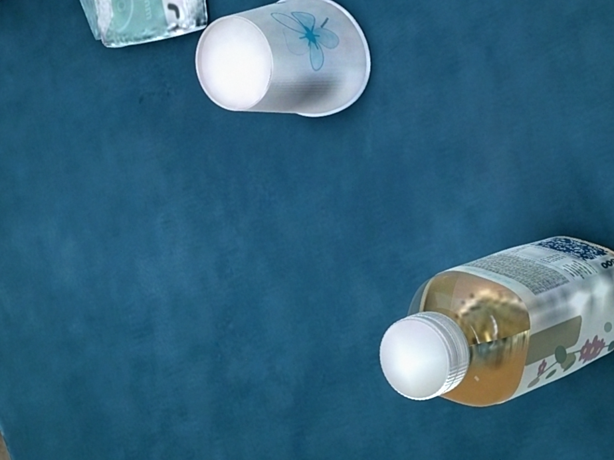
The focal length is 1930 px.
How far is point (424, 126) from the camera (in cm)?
109.3
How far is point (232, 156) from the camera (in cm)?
116.9
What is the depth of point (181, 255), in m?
1.201
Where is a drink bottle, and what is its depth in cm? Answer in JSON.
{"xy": [523, 328], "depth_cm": 92.6}
